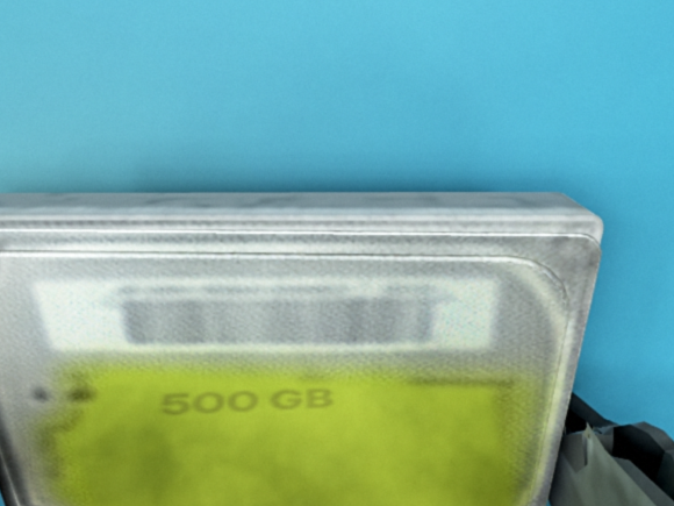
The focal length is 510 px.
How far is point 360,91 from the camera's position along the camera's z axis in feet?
0.22

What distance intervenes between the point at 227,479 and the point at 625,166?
0.07 m

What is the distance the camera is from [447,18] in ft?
0.21

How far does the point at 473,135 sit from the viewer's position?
7.0 cm

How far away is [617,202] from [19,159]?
0.278 ft

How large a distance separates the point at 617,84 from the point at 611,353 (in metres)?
0.04

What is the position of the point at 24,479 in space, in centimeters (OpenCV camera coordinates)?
(-3.9, 2.8, 6.3)

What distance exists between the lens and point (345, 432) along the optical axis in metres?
0.06

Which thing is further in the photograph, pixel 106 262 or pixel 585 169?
pixel 585 169

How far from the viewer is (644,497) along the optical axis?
0.155 feet

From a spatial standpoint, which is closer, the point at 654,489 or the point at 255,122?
the point at 654,489

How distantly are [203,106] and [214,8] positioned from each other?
1.2 centimetres

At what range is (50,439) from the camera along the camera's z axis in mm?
60

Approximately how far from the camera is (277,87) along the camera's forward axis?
6.7cm

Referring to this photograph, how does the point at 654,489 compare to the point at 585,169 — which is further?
the point at 585,169

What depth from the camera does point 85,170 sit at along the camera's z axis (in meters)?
0.07

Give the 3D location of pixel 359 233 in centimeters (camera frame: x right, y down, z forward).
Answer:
(0.2, -0.2, 5.0)

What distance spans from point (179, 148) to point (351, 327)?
1.41 inches

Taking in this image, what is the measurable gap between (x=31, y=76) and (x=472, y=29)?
5.7 centimetres

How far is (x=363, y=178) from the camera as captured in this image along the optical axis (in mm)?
72

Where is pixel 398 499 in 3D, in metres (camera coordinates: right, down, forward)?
(0.007, 0.030, 0.064)
